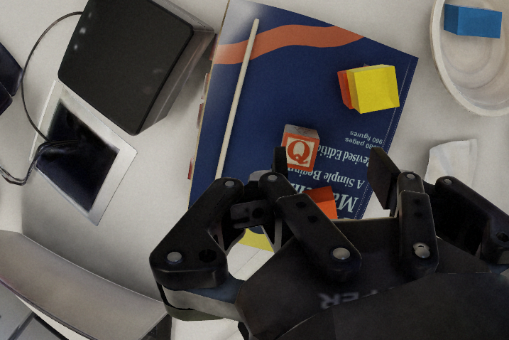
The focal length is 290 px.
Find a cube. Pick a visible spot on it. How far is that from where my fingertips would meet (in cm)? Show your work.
Where the fingertips would meet: pixel (326, 159), depth ≈ 17.6 cm
Cube: pixel (297, 156), depth ≈ 24.1 cm
Ahead = object depth - fingertip depth = 24.1 - 17.6 = 6.5 cm
Right of the fingertips ≈ -1.3 cm
Down from the fingertips ≈ 0.1 cm
Straight-line distance = sqrt(ahead^2 + right^2 + down^2) = sqrt(6.5^2 + (-1.3)^2 + 0.1^2) = 6.6 cm
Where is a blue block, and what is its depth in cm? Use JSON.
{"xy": [461, 14], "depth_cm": 22.8}
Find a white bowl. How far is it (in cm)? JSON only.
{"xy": [460, 60], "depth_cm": 27.3}
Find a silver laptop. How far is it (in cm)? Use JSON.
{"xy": [8, 262], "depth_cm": 24.3}
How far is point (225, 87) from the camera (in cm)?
25.8
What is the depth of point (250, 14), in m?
0.238
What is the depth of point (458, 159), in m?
0.304
